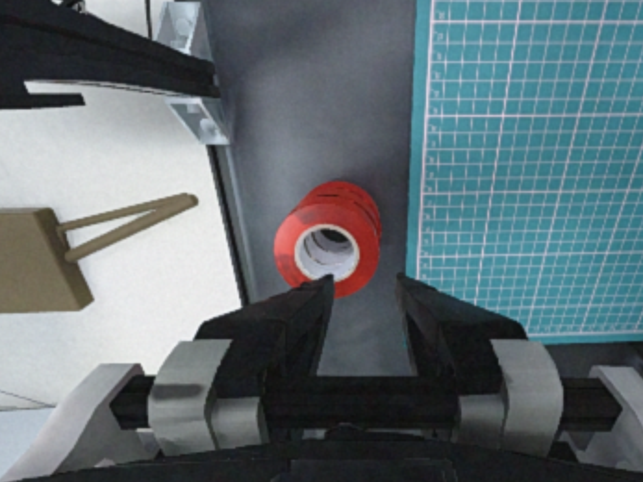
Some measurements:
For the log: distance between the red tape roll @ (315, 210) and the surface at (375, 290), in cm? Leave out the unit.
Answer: 10.8
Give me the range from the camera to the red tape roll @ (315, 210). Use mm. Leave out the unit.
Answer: 172
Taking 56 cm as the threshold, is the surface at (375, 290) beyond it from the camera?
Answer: no
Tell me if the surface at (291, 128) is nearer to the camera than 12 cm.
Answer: no
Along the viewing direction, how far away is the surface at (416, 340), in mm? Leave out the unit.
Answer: 127
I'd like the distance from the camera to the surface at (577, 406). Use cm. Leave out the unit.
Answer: 6.8
